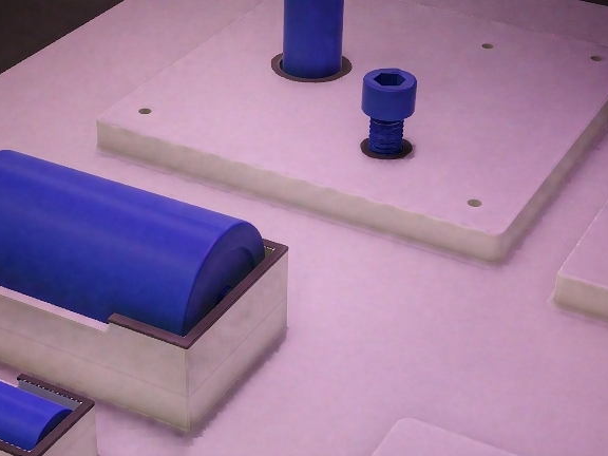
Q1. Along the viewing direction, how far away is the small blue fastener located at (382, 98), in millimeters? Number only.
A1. 327

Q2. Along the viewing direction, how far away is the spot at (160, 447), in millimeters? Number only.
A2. 258

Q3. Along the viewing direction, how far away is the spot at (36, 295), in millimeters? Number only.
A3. 269

